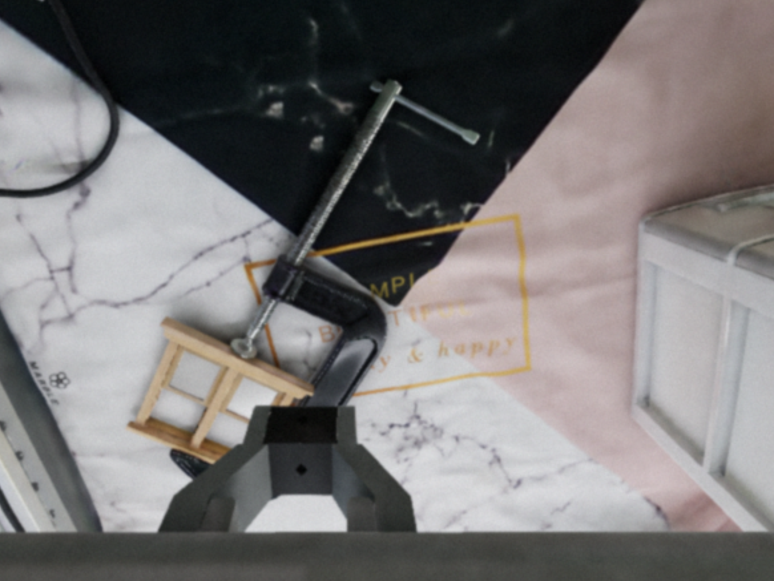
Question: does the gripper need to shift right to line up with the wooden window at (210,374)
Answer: no

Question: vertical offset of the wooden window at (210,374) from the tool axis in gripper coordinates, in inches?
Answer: It's 6.5 inches down.

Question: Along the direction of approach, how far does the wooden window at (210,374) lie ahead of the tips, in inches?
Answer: 10.5 inches in the pointing direction.

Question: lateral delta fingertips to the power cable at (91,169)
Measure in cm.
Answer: Something like 20.4 centimetres left.

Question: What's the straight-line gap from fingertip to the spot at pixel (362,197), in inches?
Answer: Something like 11.0 inches.

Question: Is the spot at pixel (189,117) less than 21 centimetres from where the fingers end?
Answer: no

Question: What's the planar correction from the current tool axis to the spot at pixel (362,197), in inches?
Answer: Move 1.1 inches right and 0.6 inches up.

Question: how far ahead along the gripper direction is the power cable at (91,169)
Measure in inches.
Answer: The power cable at (91,169) is 10.6 inches ahead.

